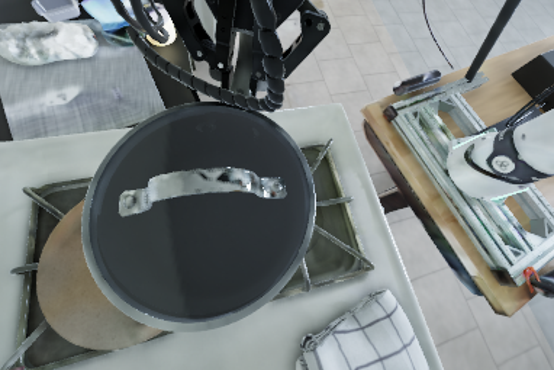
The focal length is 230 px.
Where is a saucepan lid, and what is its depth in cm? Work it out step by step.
Location: (148, 227)
Edge pixels: (120, 138), (276, 294)
Span in pixels = √((276 - 120)² + (294 - 138)²) = 221 px
Actual span ≈ 16.5 cm
Distance = focal length × actual span / span in pixels = 230 × 16.5 / 221 = 17.2 cm
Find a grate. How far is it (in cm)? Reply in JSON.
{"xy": [81, 357], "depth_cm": 26.1}
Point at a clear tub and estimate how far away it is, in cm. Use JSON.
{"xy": [55, 13], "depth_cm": 58.5}
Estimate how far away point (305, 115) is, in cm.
41.4
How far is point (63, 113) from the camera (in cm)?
52.4
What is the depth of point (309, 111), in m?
0.416
